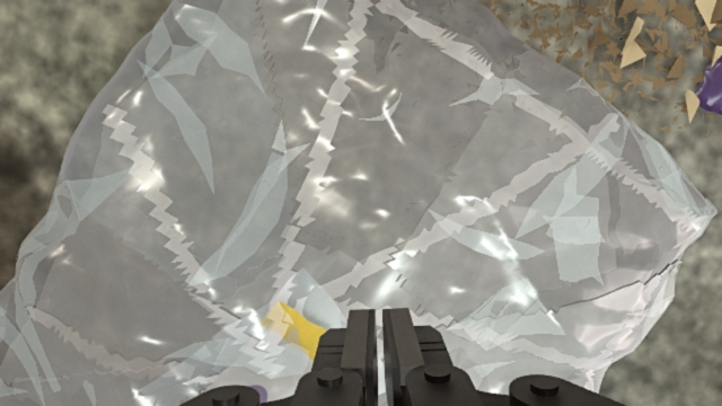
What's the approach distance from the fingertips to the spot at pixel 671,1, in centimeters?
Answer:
17.1 cm
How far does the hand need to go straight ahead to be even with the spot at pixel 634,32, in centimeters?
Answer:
16.7 cm
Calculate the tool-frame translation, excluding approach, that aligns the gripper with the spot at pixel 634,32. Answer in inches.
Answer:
Right: 5.2 in, up: 3.8 in
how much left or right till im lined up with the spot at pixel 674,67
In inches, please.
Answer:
Right: 6.0 in
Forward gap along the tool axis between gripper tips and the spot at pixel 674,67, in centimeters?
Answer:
16.7 cm
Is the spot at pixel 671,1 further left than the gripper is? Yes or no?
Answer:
No
